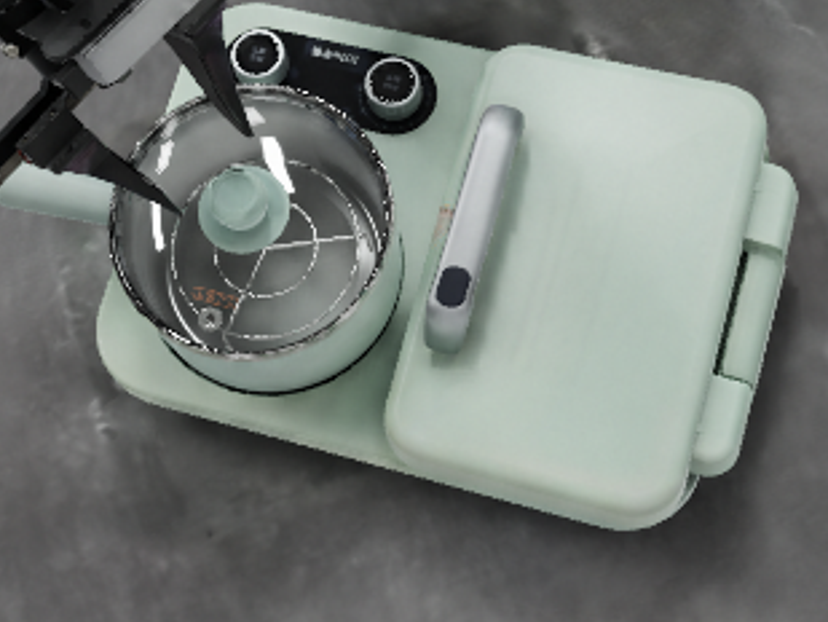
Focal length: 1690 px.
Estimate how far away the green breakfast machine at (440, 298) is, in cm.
98.1
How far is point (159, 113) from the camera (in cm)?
110.8
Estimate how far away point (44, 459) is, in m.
1.049
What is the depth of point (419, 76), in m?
1.025
